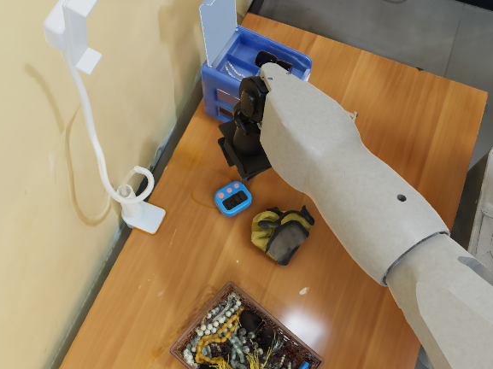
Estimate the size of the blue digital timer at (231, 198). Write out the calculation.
Real size ≈ 7.0 cm
Edge pixels: (218, 207), (247, 189)
Size in pixels = sqrt((247 - 218)^2 + (207 - 189)^2) = 34 px
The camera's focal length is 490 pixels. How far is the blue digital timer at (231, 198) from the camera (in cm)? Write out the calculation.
Distance from the camera = focal length * real size / size in pixels = 490 * 7.0 / 34 = 100.9 cm
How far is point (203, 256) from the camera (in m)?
0.95
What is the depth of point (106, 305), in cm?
91.5
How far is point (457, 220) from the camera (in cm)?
110.3
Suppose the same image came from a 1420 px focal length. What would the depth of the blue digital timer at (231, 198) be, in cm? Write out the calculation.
Distance from the camera = focal length * real size / size in pixels = 1420 * 7.0 / 34 = 292.4 cm
